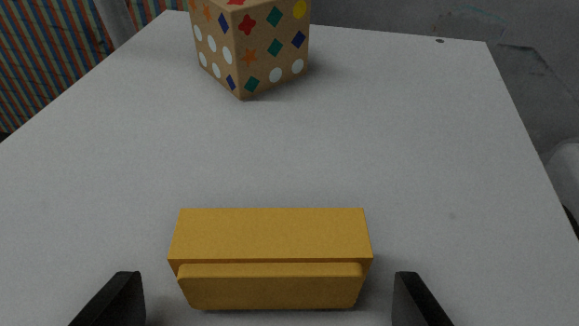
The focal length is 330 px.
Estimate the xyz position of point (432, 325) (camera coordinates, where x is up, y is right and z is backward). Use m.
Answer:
(-0.041, 0.036, -0.083)

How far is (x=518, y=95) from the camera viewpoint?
86.1 centimetres

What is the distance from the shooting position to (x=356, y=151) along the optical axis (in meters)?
0.182

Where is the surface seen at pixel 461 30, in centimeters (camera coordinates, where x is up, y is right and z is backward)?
(31.9, 41.3, -78.5)

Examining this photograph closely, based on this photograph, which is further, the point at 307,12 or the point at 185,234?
the point at 307,12

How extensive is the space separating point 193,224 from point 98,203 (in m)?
0.074

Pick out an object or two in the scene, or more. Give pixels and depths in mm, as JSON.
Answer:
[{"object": "yellow toy brick", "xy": [207, 250], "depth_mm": 102}]

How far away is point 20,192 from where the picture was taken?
0.158 m

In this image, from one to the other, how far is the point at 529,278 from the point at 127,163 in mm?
192

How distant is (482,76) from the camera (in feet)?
0.784

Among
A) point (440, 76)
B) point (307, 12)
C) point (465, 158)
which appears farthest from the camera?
point (440, 76)

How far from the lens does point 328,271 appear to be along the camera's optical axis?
0.101 m

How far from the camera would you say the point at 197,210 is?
0.369 feet

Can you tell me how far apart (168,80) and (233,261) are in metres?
0.170

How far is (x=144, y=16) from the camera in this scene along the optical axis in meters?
0.742

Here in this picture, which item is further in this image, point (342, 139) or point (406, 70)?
point (406, 70)

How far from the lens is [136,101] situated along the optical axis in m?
0.211

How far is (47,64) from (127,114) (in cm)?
91.8
